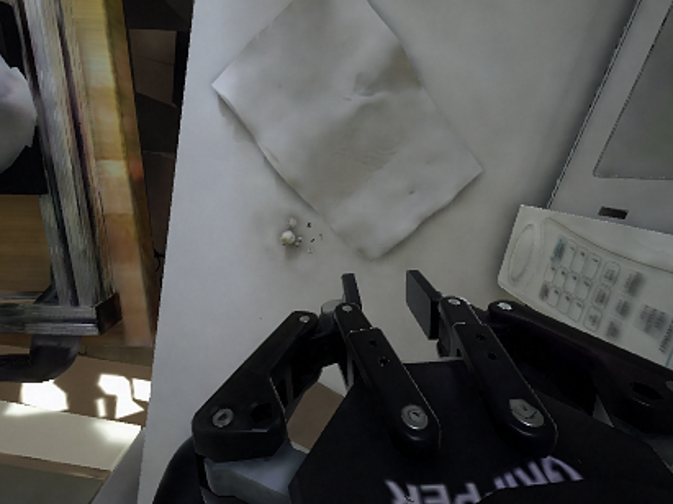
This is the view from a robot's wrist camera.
Query: how to center the jaws on the white towel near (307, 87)? left or right, up or down, how much
Report lengths in inches.
Result: Left by 1.9 in / up by 5.8 in.
Query: how to center the jaws on point (208, 69)? left or right, up or down, how much
Report lengths in inches.
Result: Left by 6.0 in / up by 6.5 in.
Query: How far is the white towel in front of your fingers, counting only the direction they point in inches?
Result: 7.2 in.
